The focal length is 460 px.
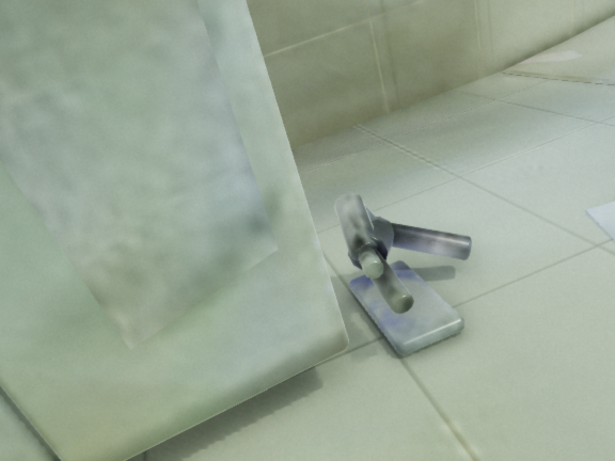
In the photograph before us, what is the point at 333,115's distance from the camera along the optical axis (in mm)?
463

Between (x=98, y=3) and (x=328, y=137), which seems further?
(x=328, y=137)

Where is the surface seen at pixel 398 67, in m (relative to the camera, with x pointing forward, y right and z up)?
(0.464, 0.090, 0.161)

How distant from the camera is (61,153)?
0.374 ft

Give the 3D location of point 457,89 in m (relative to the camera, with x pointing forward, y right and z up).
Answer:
(0.487, 0.155, 0.146)

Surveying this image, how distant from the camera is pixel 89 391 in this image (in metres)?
0.14

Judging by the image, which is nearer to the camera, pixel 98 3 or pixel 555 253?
pixel 98 3

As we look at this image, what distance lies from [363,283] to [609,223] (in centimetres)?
12.1

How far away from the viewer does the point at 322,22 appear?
0.42 m

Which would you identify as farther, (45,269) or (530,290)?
(530,290)

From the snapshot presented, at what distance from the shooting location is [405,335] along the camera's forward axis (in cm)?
19.2

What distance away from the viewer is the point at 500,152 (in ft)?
1.09

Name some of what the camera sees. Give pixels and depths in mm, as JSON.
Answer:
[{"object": "small grey fastener", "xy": [394, 292], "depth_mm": 179}]

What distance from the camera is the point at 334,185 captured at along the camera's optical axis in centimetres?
35.9

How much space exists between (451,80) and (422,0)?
0.09 meters

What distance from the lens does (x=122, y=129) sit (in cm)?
11.7

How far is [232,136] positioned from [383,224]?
0.11m

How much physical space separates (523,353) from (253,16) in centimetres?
35.1
